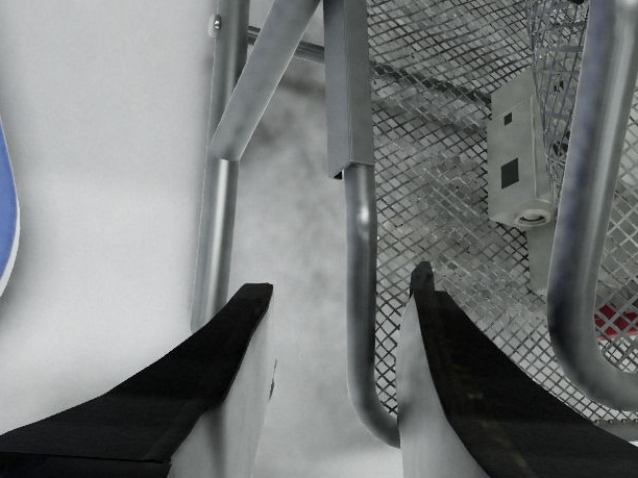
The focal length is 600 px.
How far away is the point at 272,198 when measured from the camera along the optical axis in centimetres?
19.3

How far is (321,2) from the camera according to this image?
0.225 metres

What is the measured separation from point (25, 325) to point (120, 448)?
10.3cm

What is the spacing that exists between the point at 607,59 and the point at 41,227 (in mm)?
141

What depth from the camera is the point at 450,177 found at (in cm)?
23.1

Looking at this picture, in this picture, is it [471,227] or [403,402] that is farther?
[471,227]

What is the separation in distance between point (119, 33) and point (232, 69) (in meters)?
0.041

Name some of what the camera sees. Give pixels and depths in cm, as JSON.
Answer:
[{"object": "silver mesh rack", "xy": [584, 207], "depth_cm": 7.2}]

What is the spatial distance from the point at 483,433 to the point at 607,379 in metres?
0.026

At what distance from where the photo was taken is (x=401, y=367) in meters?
0.120

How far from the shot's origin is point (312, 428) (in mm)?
177

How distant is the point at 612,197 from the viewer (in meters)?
0.072

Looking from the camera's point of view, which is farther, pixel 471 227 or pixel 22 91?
pixel 471 227

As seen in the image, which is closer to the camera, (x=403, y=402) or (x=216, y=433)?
(x=216, y=433)

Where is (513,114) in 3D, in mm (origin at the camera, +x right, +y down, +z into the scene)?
(54, -35, 167)

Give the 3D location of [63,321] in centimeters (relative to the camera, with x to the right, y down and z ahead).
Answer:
(-6.6, 2.1, 15.5)

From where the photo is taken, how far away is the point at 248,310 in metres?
0.109

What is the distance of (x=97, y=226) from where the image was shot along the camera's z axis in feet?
0.542
